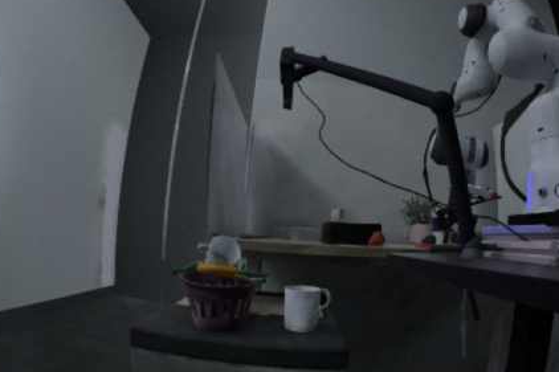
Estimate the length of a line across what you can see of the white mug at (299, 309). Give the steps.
Real size ≈ 7.3 cm
Opposite edges: (284, 309), (321, 309)
Apparent size = 321 − 284 = 37 px
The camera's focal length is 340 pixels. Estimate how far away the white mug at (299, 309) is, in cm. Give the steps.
Distance = focal length × real size ÷ apparent size = 340 × 7.3 ÷ 37 = 67.1 cm
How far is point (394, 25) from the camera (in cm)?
180.9
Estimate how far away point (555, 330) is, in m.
0.963
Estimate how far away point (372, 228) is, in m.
1.038
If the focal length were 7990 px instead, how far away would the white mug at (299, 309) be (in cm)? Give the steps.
Distance = focal length × real size ÷ apparent size = 7990 × 7.3 ÷ 37 = 1576.4 cm
